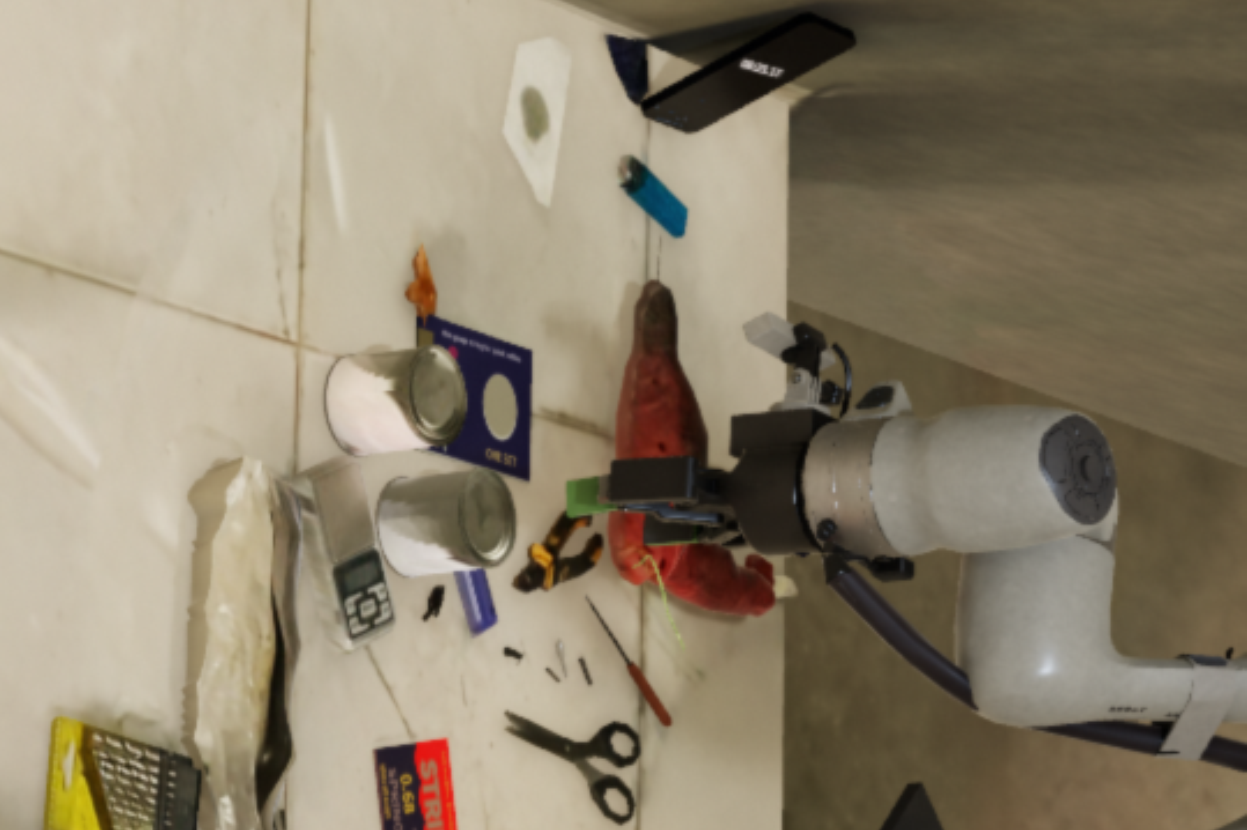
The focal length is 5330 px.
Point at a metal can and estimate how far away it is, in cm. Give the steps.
Pixel: (424, 535)
Edge pixels: (440, 474), (451, 570)
Apparent size = √((451 - 440)² + (570 - 474)²) = 97 px
Actual size ≈ 6.3 cm
Distance from the camera = focal length · actual size / apparent size = 5330 · 6.3 / 97 = 346.2 cm
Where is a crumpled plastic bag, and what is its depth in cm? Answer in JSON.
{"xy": [234, 556], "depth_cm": 330.7}
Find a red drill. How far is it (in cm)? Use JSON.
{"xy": [655, 373], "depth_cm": 368.7}
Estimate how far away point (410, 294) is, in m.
3.518
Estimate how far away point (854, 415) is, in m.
3.340
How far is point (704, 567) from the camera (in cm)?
372.2
